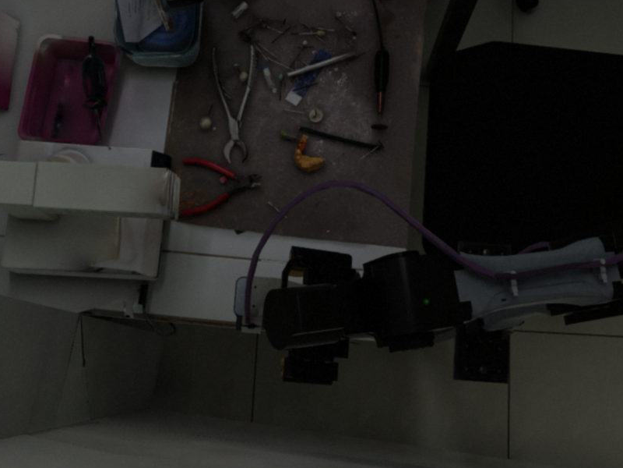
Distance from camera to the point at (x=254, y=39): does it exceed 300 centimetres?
Nope

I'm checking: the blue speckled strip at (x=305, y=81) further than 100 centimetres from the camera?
Yep

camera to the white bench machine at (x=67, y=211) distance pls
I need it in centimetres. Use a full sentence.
In camera coordinates, the white bench machine at (x=67, y=211) has a depth of 112 centimetres.

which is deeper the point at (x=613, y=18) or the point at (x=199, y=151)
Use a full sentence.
Of the point at (x=613, y=18) and the point at (x=199, y=151), the more remote from the camera is the point at (x=613, y=18).

